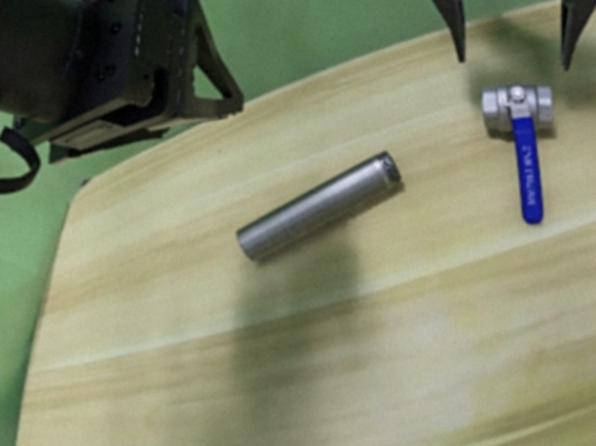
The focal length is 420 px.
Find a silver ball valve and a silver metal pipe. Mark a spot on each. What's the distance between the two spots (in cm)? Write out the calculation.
Silver ball valve: pixel (500, 107), depth ≈ 31.8 cm
Silver metal pipe: pixel (346, 184), depth ≈ 34.7 cm
Difference in the image plane ≈ 14.7 cm
Depth difference = 34.7 − 31.8 = 2.9 cm
Distance = √(difference in the image plane² + depth difference²) = √(14.7² + 2.9²) = 15.0 cm
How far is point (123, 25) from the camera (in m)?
0.135
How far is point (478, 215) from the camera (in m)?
0.315
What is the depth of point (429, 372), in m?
0.267
